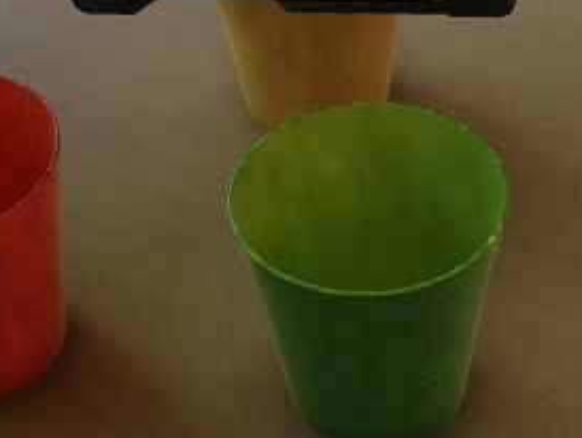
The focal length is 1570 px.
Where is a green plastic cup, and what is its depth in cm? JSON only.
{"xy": [381, 266], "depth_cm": 48.8}
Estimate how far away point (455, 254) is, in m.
0.467
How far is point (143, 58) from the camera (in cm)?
61.7
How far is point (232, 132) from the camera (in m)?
0.579
